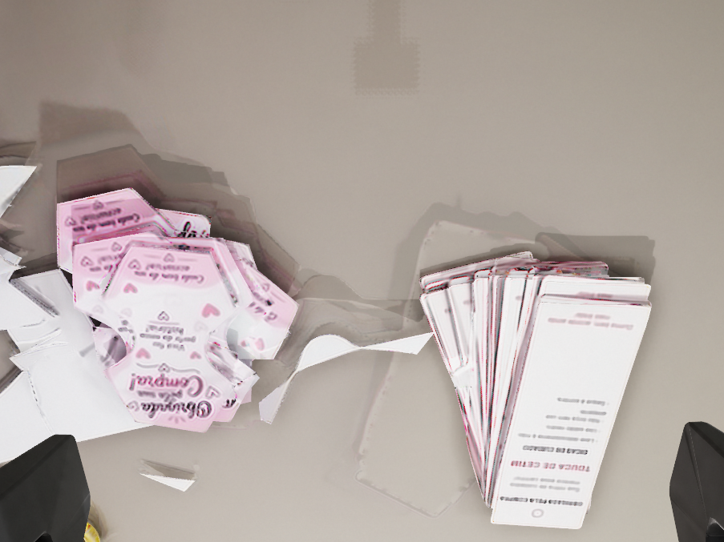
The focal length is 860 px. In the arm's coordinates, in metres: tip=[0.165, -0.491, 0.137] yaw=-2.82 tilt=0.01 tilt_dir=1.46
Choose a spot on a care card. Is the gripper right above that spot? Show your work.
Care card: at (581, 378)
Where the gripper would land: (383, 68)
Gap right in the picture ≈ 0.079 m
Gap up in the picture ≈ -0.120 m
Picture right, in the arm's axes = (cos(yaw), sin(yaw)) = (cos(-2.82), sin(-2.82)) = (-0.949, -0.316)
Picture up, in the arm's axes = (-sin(yaw), cos(yaw)) = (0.316, -0.949)
Move = gap right · picture right + gap up · picture up = 0.079 · (-0.949, -0.316) + (-0.120) · (0.316, -0.949) = (-0.113, 0.089) m
New position = tip + move = (0.165, -0.491) + (-0.113, 0.089) = (0.052, -0.402) m
Length of the move = √((-0.113)² + 0.089²) = 0.144 m
Lined up (within 0.02 m)? 0.144 ≥ 0.02, so no
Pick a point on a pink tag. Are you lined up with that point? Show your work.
Pink tag: at (181, 320)
Where the gripper would land: (383, 68)
Gap right in the picture ≈ -0.075 m
Gap up in the picture ≈ -0.090 m
Picture right, in the arm's axes = (cos(yaw), sin(yaw)) = (cos(-2.82), sin(-2.82)) = (-0.949, -0.316)
Picture up, in the arm's axes = (-sin(yaw), cos(yaw)) = (0.316, -0.949)
Move = gap right · picture right + gap up · picture up = -0.075 · (-0.949, -0.316) + (-0.090) · (0.316, -0.949) = (0.043, 0.109) m
New position = tip + move = (0.165, -0.491) + (0.043, 0.109) = (0.208, -0.382) m
Length of the move = √(0.043² + 0.109²) = 0.117 m
Lined up (within 0.02 m)? 0.117 ≥ 0.02, so no
